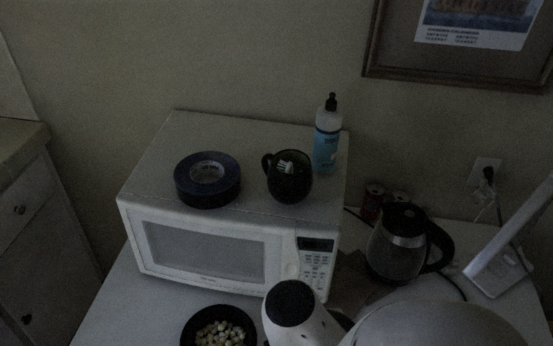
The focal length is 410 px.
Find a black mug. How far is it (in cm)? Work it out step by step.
Position in the image: (284, 189)
Edge pixels: (283, 150), (296, 204)
Apparent size = √((296 − 283)² + (204 − 150)²) = 56 px
Actual size ≈ 12.6 cm
Depth = focal length × actual size ÷ apparent size = 410 × 12.6 ÷ 56 = 92.2 cm
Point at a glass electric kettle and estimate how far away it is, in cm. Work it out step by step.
Position in the image: (386, 256)
Edge pixels: (398, 285), (423, 210)
Apparent size = √((423 − 398)² + (285 − 210)²) = 79 px
Actual size ≈ 22.5 cm
Depth = focal length × actual size ÷ apparent size = 410 × 22.5 ÷ 79 = 116.8 cm
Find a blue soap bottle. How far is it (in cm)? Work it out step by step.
Position in the image: (323, 158)
Edge pixels: (314, 137), (338, 141)
Apparent size = √((338 − 314)² + (141 − 137)²) = 24 px
Actual size ≈ 5.9 cm
Depth = focal length × actual size ÷ apparent size = 410 × 5.9 ÷ 24 = 100.8 cm
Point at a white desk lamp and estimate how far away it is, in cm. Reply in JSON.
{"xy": [496, 251], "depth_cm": 100.1}
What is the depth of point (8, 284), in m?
1.328
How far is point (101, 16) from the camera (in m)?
1.086
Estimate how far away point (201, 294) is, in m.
1.134
